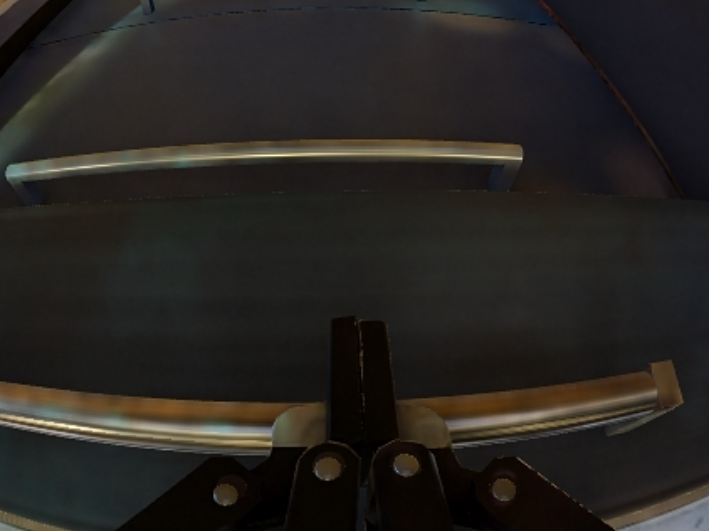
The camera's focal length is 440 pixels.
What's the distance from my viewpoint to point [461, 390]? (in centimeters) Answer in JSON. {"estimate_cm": 15.2}
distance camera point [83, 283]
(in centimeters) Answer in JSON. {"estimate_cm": 17.0}
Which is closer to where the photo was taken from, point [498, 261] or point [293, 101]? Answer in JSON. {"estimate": "point [498, 261]"}
